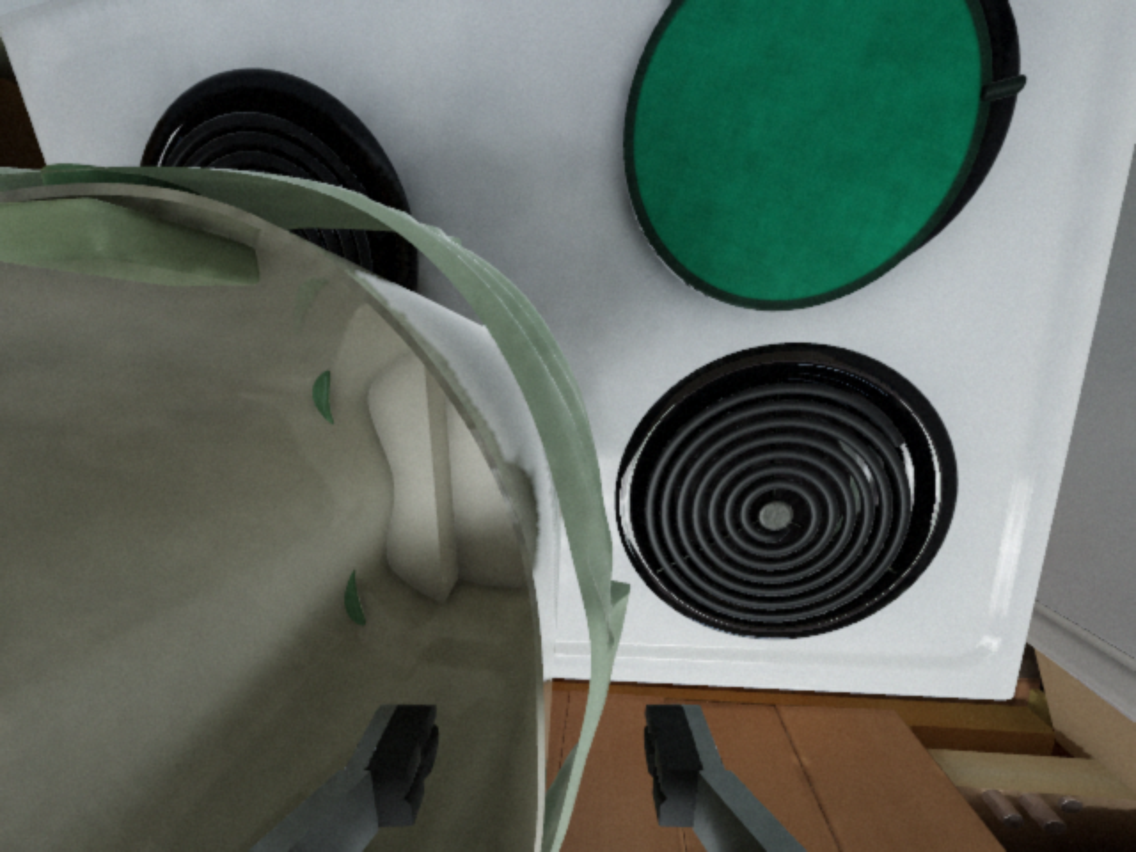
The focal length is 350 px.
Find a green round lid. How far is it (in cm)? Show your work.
Position in the image: (730, 118)
Endpoints: (623, 156), (975, 156)
Size in the image = 975 - 623 = 352 px
True size ≈ 19.1 cm
Depth = focal length * true size / size in the image = 350 * 19.1 / 352 = 19.0 cm
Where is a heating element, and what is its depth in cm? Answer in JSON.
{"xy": [769, 519], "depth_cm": 26.3}
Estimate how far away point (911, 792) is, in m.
0.960
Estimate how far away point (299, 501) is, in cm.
20.0
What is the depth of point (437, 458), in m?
0.271
